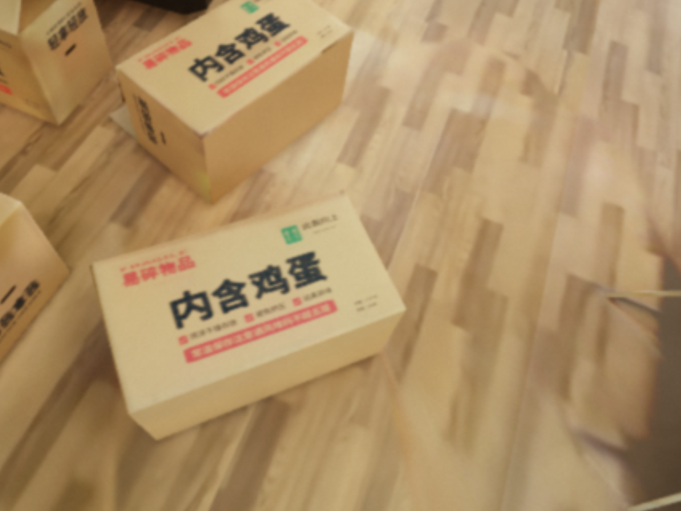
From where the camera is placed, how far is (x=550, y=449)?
137.4cm

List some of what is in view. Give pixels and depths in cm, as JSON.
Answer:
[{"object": "brown cardboard box", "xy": [217, 73], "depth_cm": 143.2}]

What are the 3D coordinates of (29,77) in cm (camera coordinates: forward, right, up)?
(148.9, -89.3, 50.9)

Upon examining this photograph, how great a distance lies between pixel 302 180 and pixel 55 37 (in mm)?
818

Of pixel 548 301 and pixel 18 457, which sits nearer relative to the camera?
pixel 18 457

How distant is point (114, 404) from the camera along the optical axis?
1280 millimetres

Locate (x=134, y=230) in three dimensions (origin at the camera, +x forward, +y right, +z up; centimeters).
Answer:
(151.4, -60.1, 7.2)

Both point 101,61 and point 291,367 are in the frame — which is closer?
point 291,367

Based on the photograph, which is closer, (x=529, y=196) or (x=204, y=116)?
(x=204, y=116)

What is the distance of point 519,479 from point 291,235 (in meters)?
0.835

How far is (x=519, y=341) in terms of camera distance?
1.509 metres

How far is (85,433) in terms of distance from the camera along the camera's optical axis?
124.0 centimetres

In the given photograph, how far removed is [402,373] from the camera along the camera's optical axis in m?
1.417

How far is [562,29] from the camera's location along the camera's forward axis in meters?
2.215

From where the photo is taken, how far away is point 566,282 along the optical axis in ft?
5.332

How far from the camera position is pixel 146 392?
1009 mm

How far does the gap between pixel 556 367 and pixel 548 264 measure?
1.082 ft

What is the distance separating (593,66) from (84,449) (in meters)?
2.206
